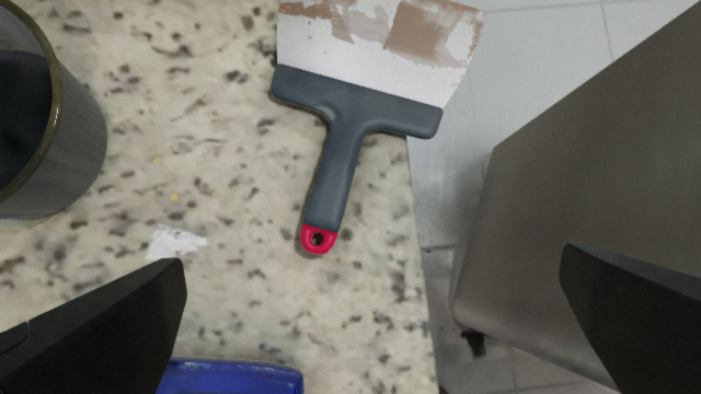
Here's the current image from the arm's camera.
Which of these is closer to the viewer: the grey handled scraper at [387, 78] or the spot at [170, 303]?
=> The spot at [170, 303]
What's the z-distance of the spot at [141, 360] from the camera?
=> 85 millimeters
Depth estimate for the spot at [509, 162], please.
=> 1119 millimeters
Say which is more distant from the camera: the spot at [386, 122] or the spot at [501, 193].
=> The spot at [501, 193]
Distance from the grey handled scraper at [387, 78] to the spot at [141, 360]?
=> 338 millimeters
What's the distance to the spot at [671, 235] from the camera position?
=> 503 millimeters
